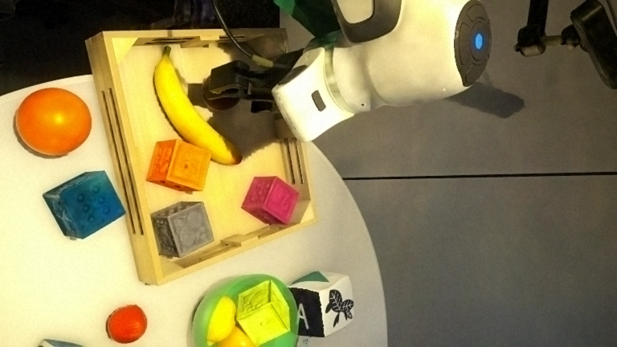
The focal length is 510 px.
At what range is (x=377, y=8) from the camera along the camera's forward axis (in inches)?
16.95

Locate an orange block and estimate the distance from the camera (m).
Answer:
(191, 162), 0.637 m

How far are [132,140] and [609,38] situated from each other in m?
0.63

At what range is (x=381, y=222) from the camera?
4.504ft

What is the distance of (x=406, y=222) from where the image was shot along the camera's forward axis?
131.4 cm

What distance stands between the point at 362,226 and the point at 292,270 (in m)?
0.19

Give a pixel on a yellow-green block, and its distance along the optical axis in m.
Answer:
[256, 304], 0.673 m

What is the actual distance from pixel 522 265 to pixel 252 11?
2.528ft

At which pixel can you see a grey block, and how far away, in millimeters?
(177, 231), 622 millimeters

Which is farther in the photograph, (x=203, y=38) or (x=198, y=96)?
(x=198, y=96)

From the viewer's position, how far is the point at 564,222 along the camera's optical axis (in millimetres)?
1041

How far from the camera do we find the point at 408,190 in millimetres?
1312

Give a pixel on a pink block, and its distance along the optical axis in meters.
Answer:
(273, 194), 0.730 meters

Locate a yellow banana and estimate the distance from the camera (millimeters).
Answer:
(177,112), 645 millimeters

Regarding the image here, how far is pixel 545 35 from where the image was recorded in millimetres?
790

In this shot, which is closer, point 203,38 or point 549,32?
point 203,38

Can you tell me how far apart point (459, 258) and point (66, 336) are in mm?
892

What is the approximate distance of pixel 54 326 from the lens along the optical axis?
1.871 ft

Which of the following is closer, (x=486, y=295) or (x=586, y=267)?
(x=586, y=267)

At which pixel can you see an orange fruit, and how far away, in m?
[68,120], 0.517 m

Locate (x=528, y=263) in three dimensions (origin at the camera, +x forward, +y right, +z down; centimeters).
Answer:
(109.3, 47.1, 19.4)

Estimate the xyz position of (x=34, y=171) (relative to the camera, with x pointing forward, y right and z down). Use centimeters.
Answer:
(56.0, -30.1, -0.2)

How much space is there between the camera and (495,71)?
1150 mm
